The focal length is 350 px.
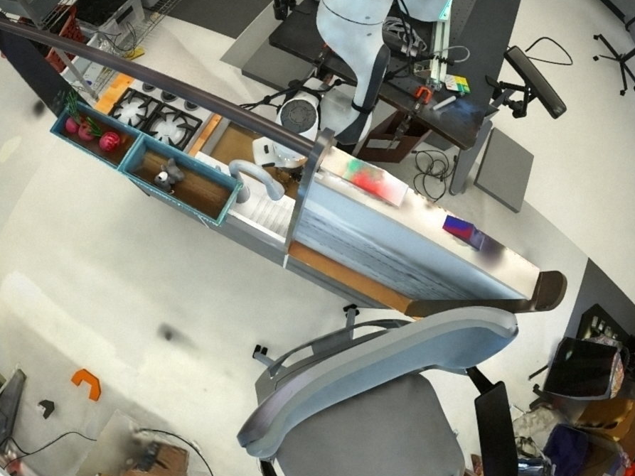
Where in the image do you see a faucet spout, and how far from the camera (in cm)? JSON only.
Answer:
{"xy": [271, 184], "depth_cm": 68.6}

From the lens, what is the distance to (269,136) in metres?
0.37

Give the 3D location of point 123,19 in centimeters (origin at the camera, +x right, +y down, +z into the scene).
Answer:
(-93.9, -106.6, 128.9)

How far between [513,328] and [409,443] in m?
0.62

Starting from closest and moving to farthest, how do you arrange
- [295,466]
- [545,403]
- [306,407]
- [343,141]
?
1. [306,407]
2. [343,141]
3. [295,466]
4. [545,403]

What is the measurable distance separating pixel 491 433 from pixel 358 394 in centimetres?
37.4

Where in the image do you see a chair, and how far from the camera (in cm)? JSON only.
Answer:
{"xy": [333, 415], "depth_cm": 84.8}

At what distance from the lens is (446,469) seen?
0.82 m

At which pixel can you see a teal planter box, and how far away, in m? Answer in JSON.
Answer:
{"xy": [208, 195], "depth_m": 0.724}

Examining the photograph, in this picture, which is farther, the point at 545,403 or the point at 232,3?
the point at 232,3

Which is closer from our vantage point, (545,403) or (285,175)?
(285,175)

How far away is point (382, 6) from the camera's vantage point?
1.452ft

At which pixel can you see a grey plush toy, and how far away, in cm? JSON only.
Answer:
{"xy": [167, 176], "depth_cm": 69.3}

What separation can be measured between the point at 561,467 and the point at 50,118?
3237 mm

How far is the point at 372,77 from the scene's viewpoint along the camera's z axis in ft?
1.85

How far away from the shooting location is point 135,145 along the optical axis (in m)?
0.67

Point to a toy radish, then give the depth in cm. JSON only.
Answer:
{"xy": [109, 145], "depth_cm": 68.1}

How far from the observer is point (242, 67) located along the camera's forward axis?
151.6cm

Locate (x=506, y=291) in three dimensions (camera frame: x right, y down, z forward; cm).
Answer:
(26.4, 7.4, 43.6)

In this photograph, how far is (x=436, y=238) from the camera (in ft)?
1.31

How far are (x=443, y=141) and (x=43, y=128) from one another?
204.1cm

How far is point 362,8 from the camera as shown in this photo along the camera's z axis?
0.44 meters
